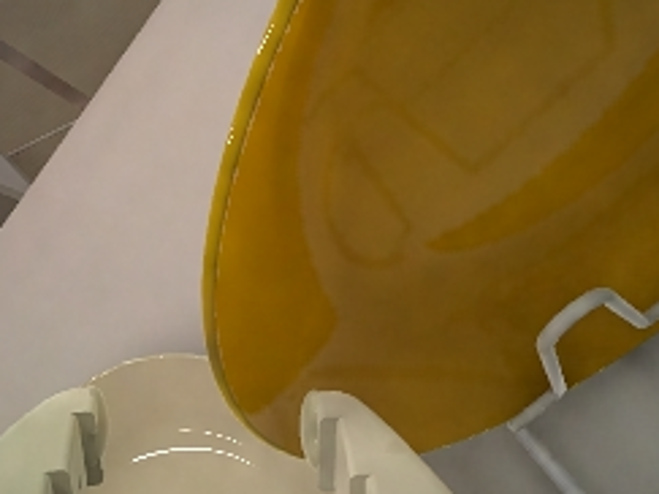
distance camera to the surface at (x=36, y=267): 35.9 cm
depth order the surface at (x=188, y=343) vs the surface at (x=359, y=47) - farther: the surface at (x=188, y=343)
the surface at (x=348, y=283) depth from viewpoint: 15.4 cm
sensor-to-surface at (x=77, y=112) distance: 151.1 cm
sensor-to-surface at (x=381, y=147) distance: 13.2 cm
